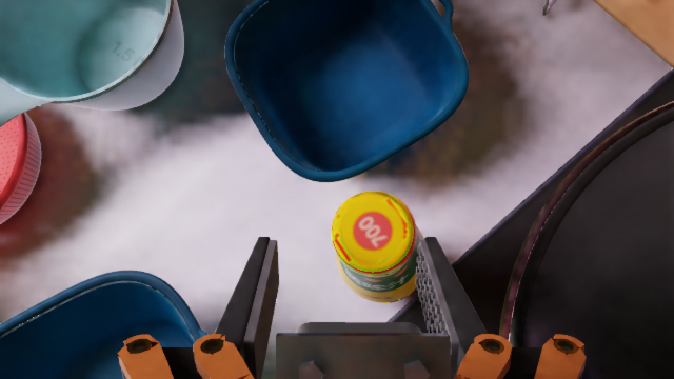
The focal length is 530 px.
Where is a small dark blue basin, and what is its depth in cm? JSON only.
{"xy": [390, 59], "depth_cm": 50.7}
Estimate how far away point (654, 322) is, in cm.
26.2
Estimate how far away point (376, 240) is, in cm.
22.8
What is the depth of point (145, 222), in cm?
50.4
